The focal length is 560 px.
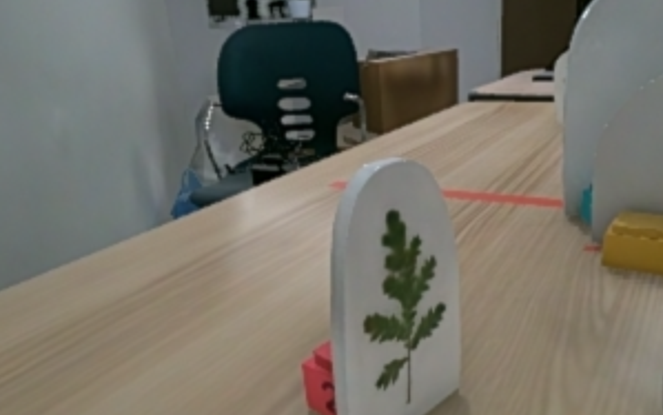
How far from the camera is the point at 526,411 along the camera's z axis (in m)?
0.188

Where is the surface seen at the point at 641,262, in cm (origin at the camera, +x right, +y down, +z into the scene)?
(16.7, 3.0, 28.1)

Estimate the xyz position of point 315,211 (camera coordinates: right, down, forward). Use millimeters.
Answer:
(-9, 5, 441)

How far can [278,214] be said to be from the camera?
0.445 metres

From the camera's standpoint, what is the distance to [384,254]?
16.4 centimetres

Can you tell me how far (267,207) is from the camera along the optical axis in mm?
464

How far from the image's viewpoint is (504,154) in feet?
1.890

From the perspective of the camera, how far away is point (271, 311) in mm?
286

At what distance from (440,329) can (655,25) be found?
0.265 m

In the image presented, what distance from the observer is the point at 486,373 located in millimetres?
213

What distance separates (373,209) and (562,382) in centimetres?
11.0

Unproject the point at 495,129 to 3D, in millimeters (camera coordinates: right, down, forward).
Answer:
(213, -96, 709)

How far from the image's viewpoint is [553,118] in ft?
2.476

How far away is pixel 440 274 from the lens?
184mm
